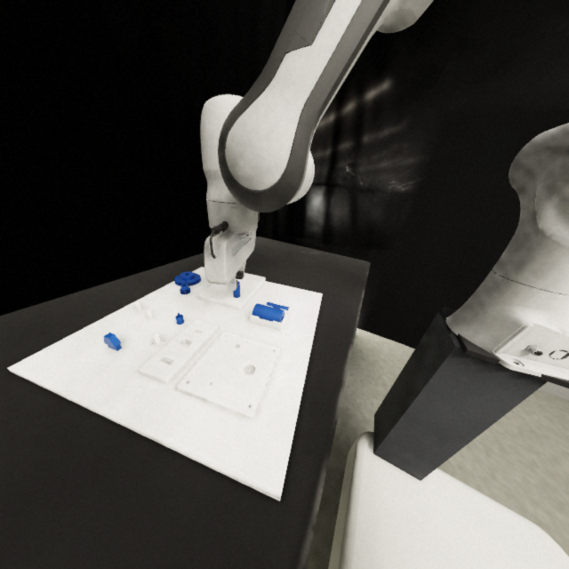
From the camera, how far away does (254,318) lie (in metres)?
0.35

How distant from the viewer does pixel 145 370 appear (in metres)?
0.25

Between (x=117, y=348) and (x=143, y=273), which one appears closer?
(x=117, y=348)

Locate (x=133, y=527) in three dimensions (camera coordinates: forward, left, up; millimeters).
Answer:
(146, 122, -197)

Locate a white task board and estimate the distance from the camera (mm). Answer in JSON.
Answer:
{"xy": [198, 375], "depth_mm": 248}

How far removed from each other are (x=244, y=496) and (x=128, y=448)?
12.9 centimetres

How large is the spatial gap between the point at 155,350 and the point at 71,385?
90 millimetres

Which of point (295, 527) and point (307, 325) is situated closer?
point (295, 527)

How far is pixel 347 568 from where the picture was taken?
42.5 centimetres

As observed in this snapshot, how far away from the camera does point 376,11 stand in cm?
13.8

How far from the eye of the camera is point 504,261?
0.34 metres

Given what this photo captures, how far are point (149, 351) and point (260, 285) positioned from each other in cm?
26.9

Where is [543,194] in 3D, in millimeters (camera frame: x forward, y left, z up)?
(289, -417, 145)

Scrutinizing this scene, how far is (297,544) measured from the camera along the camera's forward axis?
146 mm

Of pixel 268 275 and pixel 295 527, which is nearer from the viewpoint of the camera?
pixel 295 527

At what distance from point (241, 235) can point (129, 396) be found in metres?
0.28

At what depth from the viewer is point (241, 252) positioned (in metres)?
0.35

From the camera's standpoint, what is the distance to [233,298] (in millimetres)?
408
